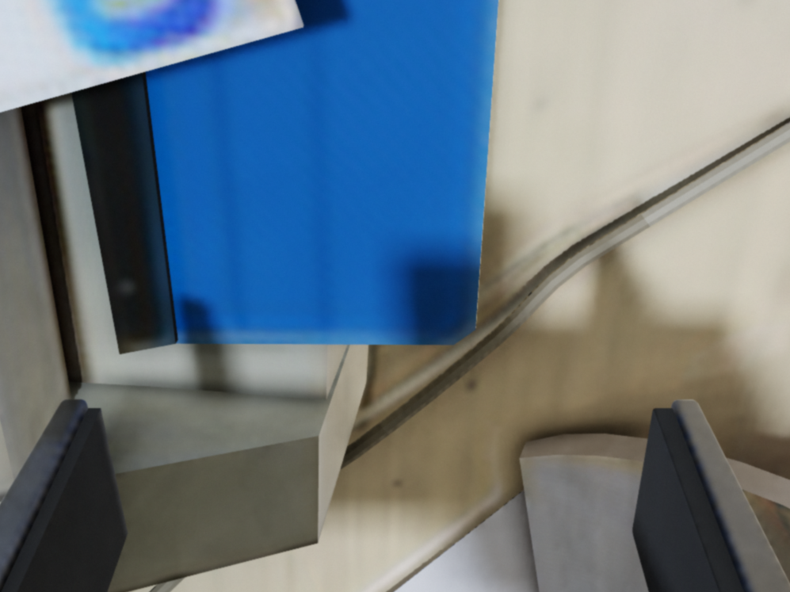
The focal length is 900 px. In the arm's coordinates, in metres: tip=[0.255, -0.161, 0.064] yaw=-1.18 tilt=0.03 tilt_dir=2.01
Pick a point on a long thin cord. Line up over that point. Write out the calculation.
Long thin cord: at (592, 252)
Going straight down, the gripper lands at: (394, 290)
Error right in the picture ≈ 0.053 m
Error up in the picture ≈ -0.020 m, after correcting for the viewing angle (in raw pixels, the point is above the landing spot)
Picture right, in the arm's axes = (cos(yaw), sin(yaw)) = (cos(-1.18), sin(-1.18)) = (0.381, -0.925)
Picture up, in the arm's axes = (-sin(yaw), cos(yaw)) = (0.925, 0.381)
Move = error right × picture right + error up × picture up = 0.053 × (0.381, -0.925) + (-0.020) × (0.925, 0.381) = (0.002, -0.057) m
Target = tip + move = (0.255, -0.161) + (0.002, -0.057) = (0.257, -0.218) m
Length of the move = √(0.002² + (-0.057)²) = 0.057 m
Already lined up (within 0.02 m)? 0.057 ≥ 0.02, so no
